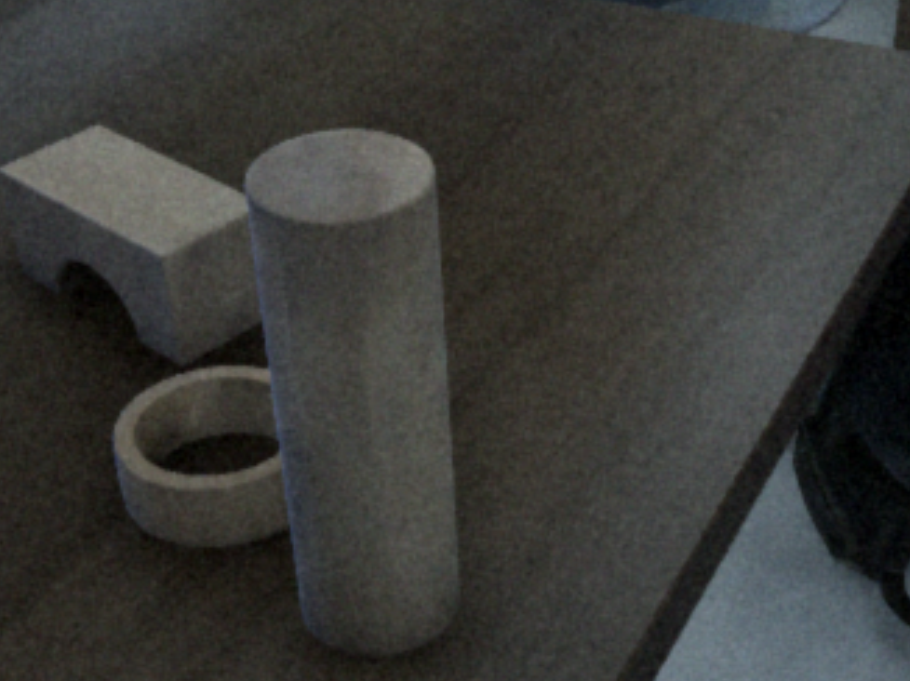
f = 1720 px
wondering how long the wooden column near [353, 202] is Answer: About 3.7 inches.
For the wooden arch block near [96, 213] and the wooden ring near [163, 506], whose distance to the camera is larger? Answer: The wooden arch block.
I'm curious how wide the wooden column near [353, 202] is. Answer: About 1.1 inches.
